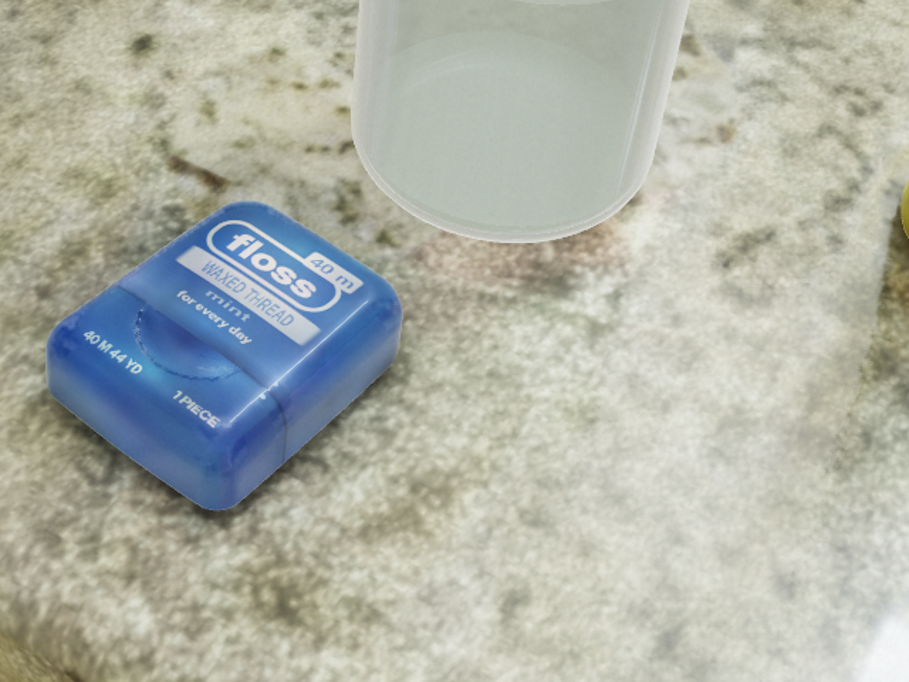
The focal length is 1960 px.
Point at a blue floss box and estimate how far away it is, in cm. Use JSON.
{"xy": [205, 360], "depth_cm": 31.4}
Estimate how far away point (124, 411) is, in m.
0.31
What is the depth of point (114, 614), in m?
0.30
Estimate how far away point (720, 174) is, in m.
0.38
